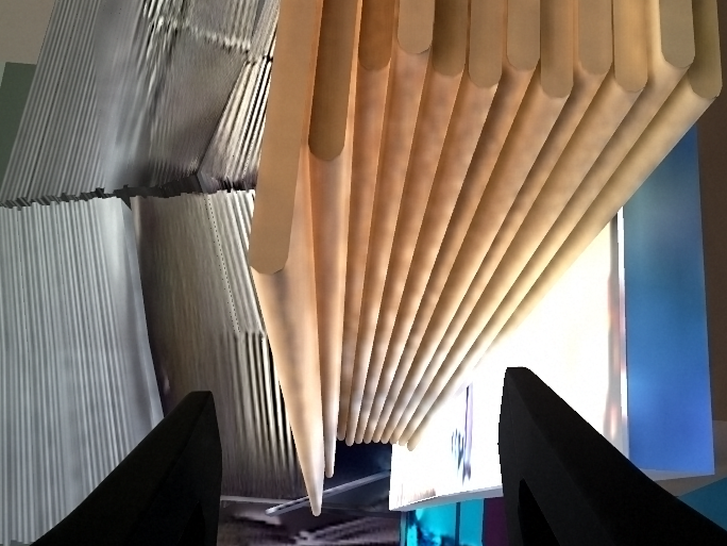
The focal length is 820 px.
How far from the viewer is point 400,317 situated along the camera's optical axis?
25.7 cm

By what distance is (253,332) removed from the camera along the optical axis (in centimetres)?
98.5

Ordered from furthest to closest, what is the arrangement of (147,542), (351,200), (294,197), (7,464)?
1. (7,464)
2. (351,200)
3. (294,197)
4. (147,542)

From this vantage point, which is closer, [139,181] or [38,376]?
[38,376]

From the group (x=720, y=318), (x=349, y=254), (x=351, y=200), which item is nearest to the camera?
(x=351, y=200)

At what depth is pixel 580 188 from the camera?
167 millimetres

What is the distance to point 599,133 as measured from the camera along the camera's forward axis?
14.1 centimetres

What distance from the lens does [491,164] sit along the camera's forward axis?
0.520 ft

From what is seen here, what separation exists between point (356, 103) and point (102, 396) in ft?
2.800

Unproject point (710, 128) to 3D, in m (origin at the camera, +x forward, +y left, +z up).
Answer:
(0.365, -0.155, 0.065)

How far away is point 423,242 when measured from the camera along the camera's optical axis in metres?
0.193

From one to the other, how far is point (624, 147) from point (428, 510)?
82.0 centimetres

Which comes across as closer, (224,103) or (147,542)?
(147,542)

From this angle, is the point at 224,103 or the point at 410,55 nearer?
the point at 410,55

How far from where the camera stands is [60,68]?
1043 mm

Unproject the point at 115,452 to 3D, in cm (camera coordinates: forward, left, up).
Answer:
(90.8, 27.4, -19.8)

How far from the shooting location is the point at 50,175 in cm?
100.1

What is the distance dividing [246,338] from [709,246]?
0.701 metres

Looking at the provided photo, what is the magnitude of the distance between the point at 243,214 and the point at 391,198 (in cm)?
86.2

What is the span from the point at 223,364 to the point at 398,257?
2.595 ft

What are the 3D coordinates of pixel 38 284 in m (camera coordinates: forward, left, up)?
(0.951, 0.374, -0.014)

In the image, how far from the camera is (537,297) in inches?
9.08

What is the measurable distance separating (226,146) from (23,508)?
48.0cm
